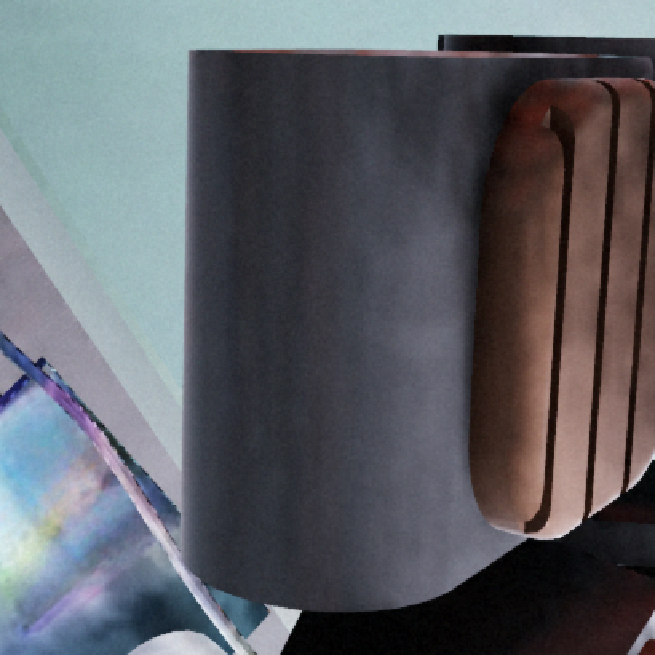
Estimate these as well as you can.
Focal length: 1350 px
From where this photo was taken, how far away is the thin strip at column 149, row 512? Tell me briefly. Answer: About 10.0 inches.
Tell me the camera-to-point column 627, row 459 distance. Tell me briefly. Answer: Around 2.3 inches.
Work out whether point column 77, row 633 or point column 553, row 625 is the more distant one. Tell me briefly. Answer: Point column 77, row 633 sits farther back.
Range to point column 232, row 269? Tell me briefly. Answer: 1.8 inches, roughly.
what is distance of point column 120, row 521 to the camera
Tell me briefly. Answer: 10.8 inches or so.
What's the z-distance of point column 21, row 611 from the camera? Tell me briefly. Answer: Approximately 10.5 inches.
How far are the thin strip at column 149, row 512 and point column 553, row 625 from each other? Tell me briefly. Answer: Close to 7.9 inches.
